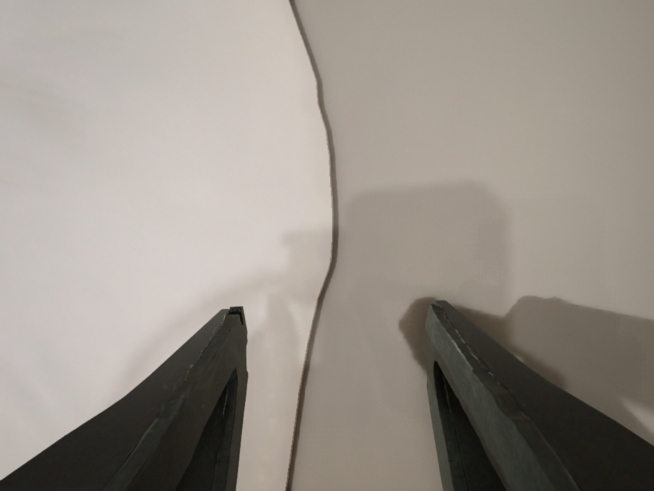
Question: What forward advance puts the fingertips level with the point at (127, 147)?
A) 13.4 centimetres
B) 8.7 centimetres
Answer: B

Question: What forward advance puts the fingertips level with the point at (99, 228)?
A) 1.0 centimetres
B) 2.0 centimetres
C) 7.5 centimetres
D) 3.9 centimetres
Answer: C

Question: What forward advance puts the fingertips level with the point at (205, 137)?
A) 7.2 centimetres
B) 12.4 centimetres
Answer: A

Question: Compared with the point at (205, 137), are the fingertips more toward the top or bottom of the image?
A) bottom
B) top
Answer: A

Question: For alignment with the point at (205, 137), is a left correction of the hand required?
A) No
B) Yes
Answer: B

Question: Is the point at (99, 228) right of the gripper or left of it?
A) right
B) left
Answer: B

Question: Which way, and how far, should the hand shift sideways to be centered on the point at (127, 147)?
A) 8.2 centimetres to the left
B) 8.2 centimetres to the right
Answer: A

